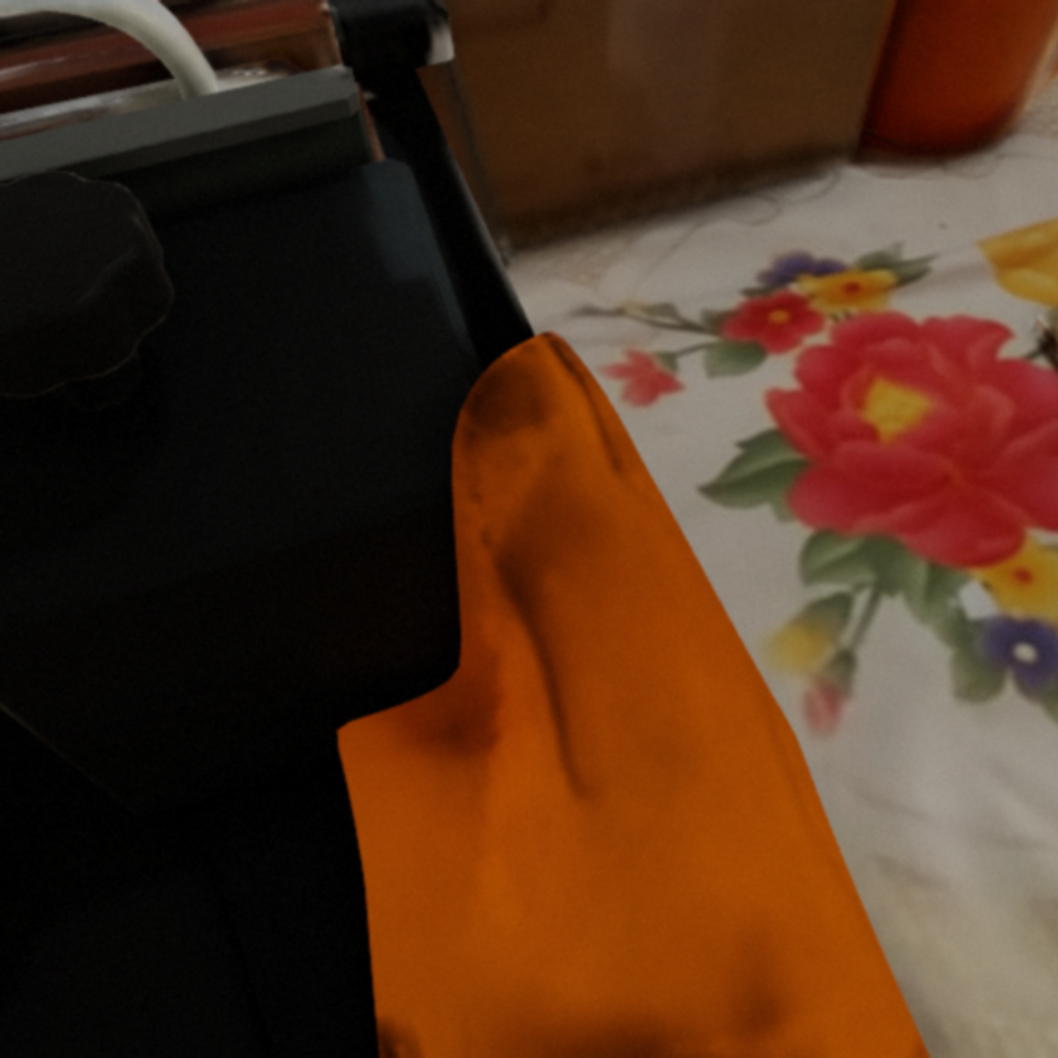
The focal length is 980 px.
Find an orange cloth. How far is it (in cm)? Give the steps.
Pixel: (632, 735)
Endpoints: (360, 851), (765, 682)
Size in pixels = √((765 − 360)² + (851 − 682)²) = 439 px
Actual size ≈ 10.2 cm
Depth = focal length × actual size / size in pixels = 980 × 10.2 / 439 = 22.8 cm
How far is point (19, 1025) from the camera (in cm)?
23.7
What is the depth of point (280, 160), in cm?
21.3
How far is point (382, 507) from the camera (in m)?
0.193
